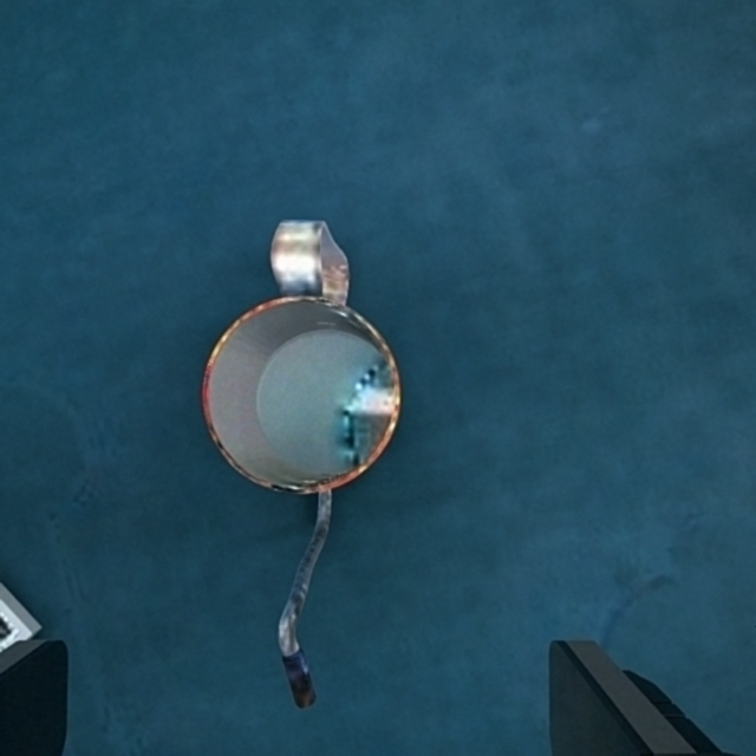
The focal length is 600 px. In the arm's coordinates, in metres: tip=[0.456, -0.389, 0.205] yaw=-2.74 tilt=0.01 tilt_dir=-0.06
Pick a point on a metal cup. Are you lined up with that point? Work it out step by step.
Metal cup: at (310, 358)
Going straight down, the gripper lands at: (353, 519)
Gap right in the image ~ -0.020 m
Gap up in the image ~ 0.073 m
Image right, in the arm's axes = (cos(yaw), sin(yaw)) = (cos(-2.74), sin(-2.74)) = (-0.920, -0.391)
Image up, in the arm's axes = (-sin(yaw), cos(yaw)) = (0.391, -0.920)
Move = gap right * image right + gap up * image up = -0.020 * (-0.920, -0.391) + 0.073 * (0.391, -0.920) = (0.047, -0.059) m
Goal = tip + move = (0.456, -0.389) + (0.047, -0.059) = (0.503, -0.448) m
Distance to move = sqrt(0.047**2 + (-0.059)**2) = 0.075 m
Lined up (within 0.02 m)? 0.075 >= 0.02, so no
